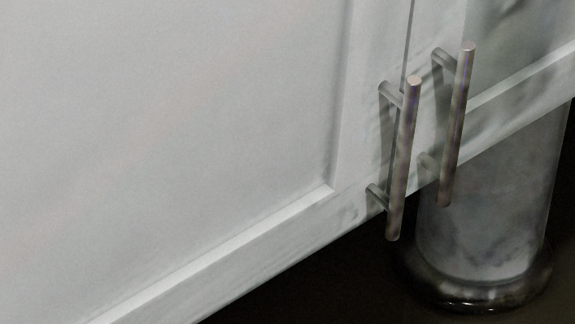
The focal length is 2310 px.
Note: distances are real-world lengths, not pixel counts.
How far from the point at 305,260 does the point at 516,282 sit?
0.212 m

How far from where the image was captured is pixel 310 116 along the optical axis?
5.381 ft

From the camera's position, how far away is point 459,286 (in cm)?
230.4

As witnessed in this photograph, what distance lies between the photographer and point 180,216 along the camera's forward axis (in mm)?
1598

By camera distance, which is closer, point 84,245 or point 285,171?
point 84,245

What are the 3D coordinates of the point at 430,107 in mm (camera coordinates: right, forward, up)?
(107, 1729, 40)

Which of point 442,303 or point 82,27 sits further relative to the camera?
point 442,303

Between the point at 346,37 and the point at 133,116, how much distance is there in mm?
188

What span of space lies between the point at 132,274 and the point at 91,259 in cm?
5.4

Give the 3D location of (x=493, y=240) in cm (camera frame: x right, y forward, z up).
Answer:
(20.0, 225.6, -7.6)

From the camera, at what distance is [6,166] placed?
1430mm

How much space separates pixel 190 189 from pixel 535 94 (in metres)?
0.364

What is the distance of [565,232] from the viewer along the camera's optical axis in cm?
239.3

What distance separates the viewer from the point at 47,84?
1411mm

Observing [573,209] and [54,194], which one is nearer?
[54,194]

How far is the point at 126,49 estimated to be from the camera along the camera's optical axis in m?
1.446

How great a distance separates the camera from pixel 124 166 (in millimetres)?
1517
